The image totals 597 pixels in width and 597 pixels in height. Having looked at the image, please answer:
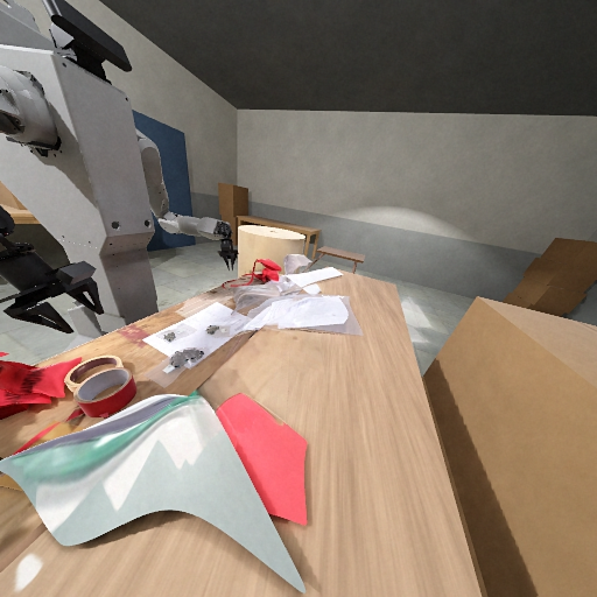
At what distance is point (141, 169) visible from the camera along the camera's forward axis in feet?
2.166

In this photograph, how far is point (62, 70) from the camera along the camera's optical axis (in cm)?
43.8

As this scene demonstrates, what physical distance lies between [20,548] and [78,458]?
6.3cm

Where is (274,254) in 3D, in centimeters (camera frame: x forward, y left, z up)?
(167.2, 22.1, 40.5)

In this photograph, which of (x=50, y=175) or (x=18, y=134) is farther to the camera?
(x=50, y=175)

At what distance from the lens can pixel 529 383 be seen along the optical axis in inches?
13.30

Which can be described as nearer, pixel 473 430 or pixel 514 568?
pixel 514 568

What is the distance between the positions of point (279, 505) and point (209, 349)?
1.561ft

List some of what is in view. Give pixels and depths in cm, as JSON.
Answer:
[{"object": "red hardware pouch", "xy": [27, 384], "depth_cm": 38.2}, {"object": "loose sheet", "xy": [322, 275], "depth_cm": 91.6}, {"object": "clear plastic bag", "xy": [315, 309], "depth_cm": 57.3}, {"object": "white instruction sheet", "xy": [212, 311], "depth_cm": 76.3}, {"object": "red tape roll", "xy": [93, 386], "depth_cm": 40.7}]

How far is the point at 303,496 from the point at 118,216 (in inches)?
35.64

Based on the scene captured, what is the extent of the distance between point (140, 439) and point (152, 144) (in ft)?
3.437

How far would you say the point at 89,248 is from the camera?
2.098ft

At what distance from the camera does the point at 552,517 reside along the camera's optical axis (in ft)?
0.839

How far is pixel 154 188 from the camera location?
0.877 m

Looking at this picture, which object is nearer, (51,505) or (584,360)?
(51,505)

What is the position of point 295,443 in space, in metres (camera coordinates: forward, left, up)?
(0.254, 0.004, -0.204)

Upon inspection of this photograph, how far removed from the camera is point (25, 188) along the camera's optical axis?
57.9cm

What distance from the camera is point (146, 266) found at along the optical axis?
2.700 feet
